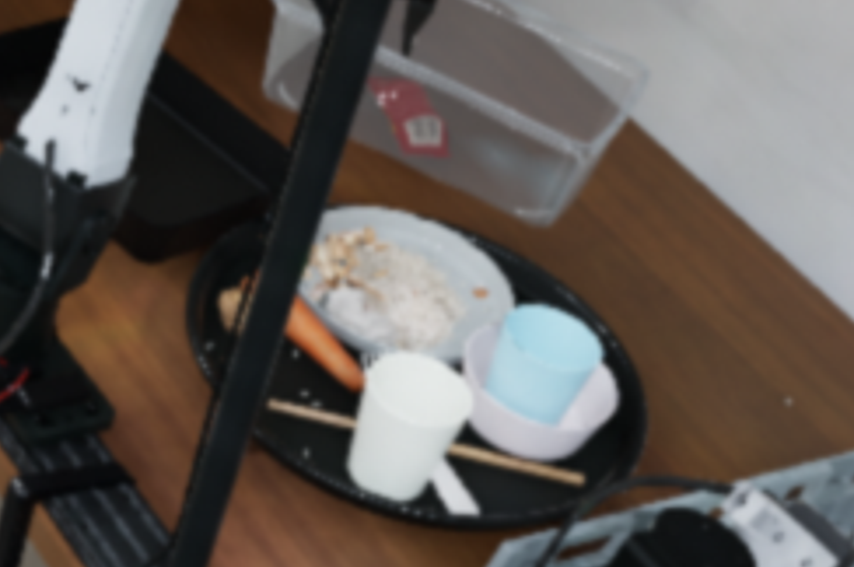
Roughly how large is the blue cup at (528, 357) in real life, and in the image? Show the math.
Real size ≈ 6.9 cm
Endpoints: (497, 342), (583, 385)
Size in pixels = √((583 - 497)² + (385 - 342)²) = 96 px
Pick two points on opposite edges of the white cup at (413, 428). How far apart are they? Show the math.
Real size ≈ 7.0 cm
Endpoints: (357, 414), (454, 438)
Size in pixels = √((454 - 357)² + (438 - 414)²) = 100 px
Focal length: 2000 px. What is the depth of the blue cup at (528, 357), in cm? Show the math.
Distance from the camera = focal length × real size / size in pixels = 2000 × 6.9 / 96 = 143.8 cm
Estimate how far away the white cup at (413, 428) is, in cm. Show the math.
Distance from the camera = focal length × real size / size in pixels = 2000 × 7.0 / 100 = 140.0 cm
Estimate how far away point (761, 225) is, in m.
1.805
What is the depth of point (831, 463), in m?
1.408
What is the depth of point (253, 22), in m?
1.867
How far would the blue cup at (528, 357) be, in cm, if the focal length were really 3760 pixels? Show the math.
Distance from the camera = focal length × real size / size in pixels = 3760 × 6.9 / 96 = 270.2 cm
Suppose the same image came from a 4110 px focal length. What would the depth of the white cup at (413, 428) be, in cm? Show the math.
Distance from the camera = focal length × real size / size in pixels = 4110 × 7.0 / 100 = 287.7 cm
